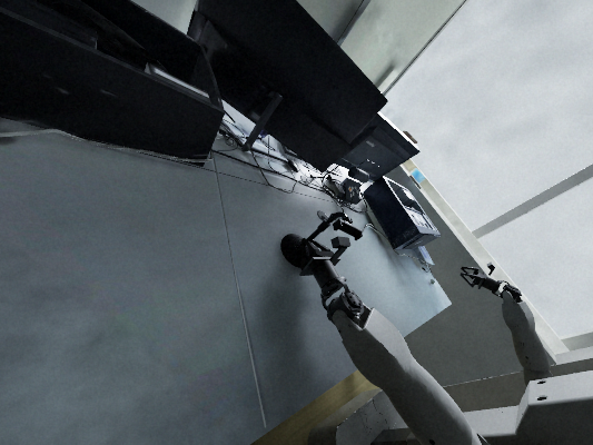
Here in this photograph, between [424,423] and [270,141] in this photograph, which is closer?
[424,423]

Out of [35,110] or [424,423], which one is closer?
[424,423]

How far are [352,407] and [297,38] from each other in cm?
154.9

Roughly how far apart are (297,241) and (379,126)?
1.908 ft

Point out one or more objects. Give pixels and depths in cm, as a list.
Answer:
- open computer case (411,219): 102.6 cm
- black slim monitor (247,58): 68.9 cm
- black phone holder (357,234): 49.1 cm

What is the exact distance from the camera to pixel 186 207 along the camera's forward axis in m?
0.530

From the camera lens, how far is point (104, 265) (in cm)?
38.1

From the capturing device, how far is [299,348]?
0.470m

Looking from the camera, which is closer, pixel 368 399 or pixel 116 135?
pixel 116 135

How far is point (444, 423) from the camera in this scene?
36.6 cm

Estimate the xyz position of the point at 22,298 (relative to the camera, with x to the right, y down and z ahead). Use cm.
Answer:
(-33.6, 9.5, 31.5)

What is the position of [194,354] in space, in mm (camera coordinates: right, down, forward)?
(-157, 211, 369)

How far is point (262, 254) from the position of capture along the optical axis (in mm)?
569

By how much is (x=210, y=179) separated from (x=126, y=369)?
441 millimetres

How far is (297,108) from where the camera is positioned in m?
0.754

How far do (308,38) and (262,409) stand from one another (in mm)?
913

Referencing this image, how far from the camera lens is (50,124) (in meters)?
0.455

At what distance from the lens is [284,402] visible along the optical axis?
39.4 cm
